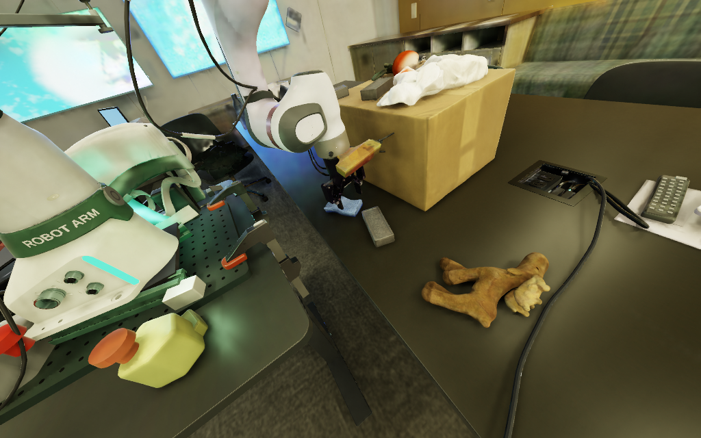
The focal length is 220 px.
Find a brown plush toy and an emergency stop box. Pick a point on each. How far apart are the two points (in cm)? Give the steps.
Brown plush toy: pixel (489, 292), depth ≈ 37.9 cm
Emergency stop box: pixel (152, 354), depth ≈ 24.5 cm
Offset across the image ≈ 46.3 cm
Depth offset = 37.9 - 24.5 = 13.4 cm
Straight-line distance = sqrt(offset across the image^2 + depth offset^2) = sqrt(46.3^2 + 13.4^2) = 48.2 cm
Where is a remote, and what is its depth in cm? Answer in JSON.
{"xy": [670, 189], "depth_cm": 48.3}
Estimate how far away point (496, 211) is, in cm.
57.3
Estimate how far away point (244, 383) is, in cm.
26.3
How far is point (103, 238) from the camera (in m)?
0.315
